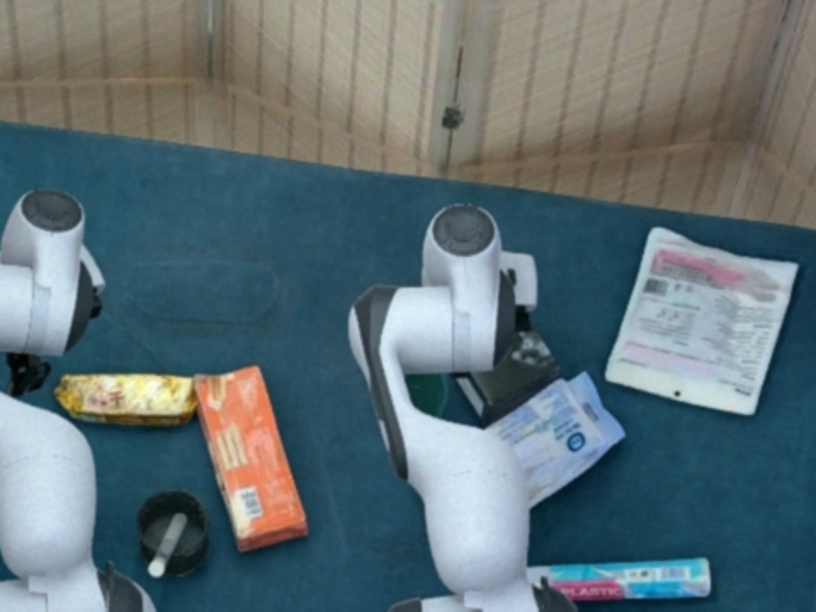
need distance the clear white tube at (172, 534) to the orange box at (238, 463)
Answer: 14 cm
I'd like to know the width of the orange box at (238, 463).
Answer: 9 cm
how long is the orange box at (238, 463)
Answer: 23 cm
